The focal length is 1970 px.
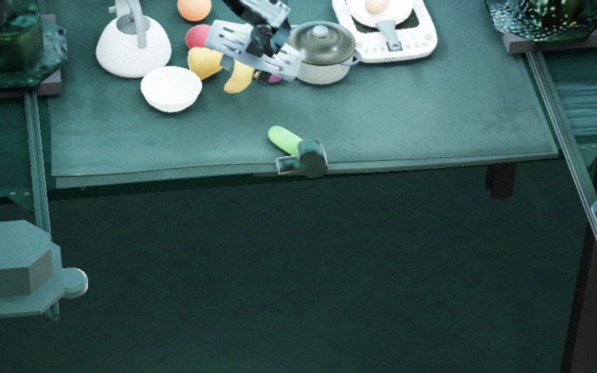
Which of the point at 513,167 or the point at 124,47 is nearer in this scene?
the point at 124,47

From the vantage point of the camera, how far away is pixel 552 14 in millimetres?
3354

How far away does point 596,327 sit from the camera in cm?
364.7

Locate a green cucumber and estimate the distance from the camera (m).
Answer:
(282,141), 3.159 m

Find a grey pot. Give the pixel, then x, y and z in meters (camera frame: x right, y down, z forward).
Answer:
(314, 78), at (0.027, -0.181, 3.281)

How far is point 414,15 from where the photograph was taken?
11.152 ft

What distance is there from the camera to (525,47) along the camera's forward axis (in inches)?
132.22

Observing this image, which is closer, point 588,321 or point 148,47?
point 148,47

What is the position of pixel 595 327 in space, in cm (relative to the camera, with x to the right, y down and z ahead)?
(55.0, 26.2, 364.6)

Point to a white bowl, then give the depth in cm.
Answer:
(183, 88), 328.1 cm

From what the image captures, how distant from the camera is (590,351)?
3.690 meters

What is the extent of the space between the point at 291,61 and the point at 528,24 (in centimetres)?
46.9

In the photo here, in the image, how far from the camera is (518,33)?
3358 millimetres

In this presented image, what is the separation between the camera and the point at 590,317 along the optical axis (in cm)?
362.5

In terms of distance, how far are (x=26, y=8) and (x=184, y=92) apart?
29.5cm

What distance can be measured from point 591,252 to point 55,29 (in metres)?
1.027

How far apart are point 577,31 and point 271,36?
24.47 inches

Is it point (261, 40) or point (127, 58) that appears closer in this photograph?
point (261, 40)

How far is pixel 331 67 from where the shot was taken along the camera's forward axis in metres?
3.264

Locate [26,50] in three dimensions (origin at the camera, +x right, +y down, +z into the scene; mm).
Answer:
(-446, -224, 3230)
